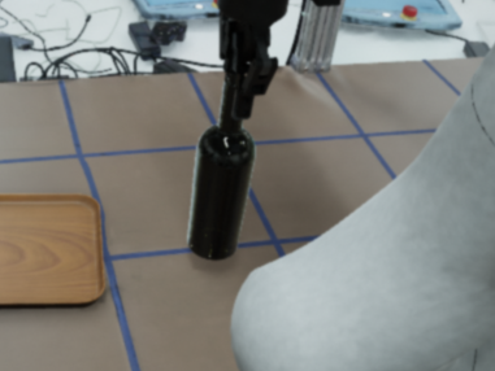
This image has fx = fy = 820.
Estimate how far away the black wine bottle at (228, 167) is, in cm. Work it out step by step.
True size ≈ 6.9 cm
Edges: (195, 161), (251, 172)
Size in the image = sqrt((251 - 195)^2 + (172 - 161)^2) = 57 px
Depth = focal length * true size / size in the image = 820 * 6.9 / 57 = 99.3 cm
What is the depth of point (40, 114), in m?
1.383
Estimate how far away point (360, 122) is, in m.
1.421
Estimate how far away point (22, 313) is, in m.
1.016
